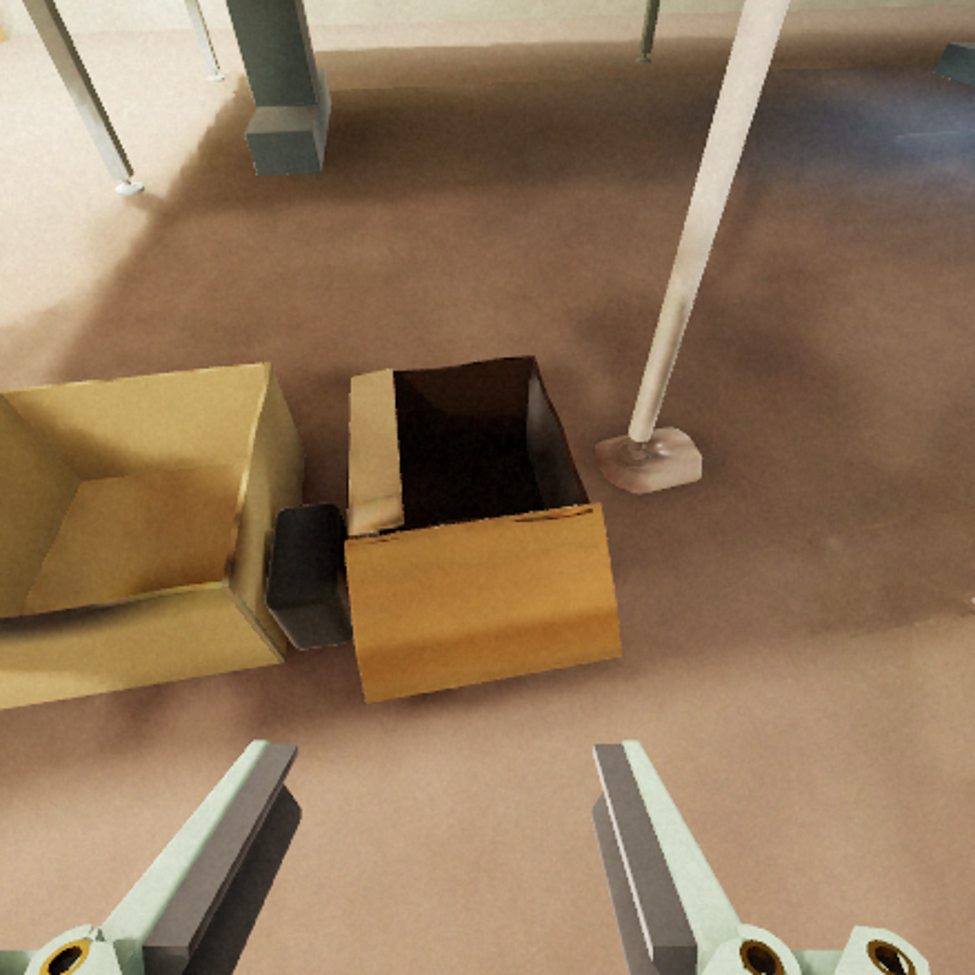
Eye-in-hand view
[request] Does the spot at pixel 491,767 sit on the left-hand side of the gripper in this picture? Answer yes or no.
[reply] no
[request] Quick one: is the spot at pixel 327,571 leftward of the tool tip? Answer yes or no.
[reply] yes
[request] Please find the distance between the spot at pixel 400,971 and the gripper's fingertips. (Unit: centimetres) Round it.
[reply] 45 centimetres
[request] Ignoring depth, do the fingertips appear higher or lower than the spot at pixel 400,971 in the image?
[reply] higher
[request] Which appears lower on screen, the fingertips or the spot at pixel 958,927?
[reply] the spot at pixel 958,927
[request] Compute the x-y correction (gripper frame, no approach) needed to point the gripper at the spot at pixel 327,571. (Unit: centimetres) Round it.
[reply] left by 16 centimetres / down by 9 centimetres
